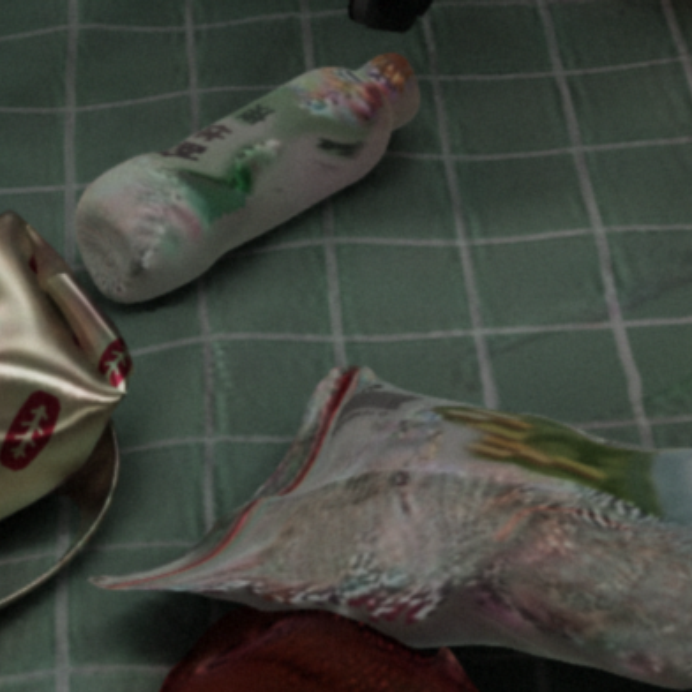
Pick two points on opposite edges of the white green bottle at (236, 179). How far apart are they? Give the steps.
Actual size ≈ 3.4 cm
Edge pixels: (209, 125), (262, 232)
Apparent size = √((262 - 209)² + (232 - 125)²) = 119 px
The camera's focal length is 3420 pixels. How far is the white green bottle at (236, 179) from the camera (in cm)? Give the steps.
Depth = focal length × actual size / apparent size = 3420 × 3.4 / 119 = 97.7 cm
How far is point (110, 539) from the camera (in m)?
0.86
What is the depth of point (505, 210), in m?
0.99
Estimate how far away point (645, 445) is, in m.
0.89
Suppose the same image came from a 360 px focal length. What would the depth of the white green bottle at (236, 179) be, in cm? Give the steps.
Depth = focal length × actual size / apparent size = 360 × 3.4 / 119 = 10.3 cm
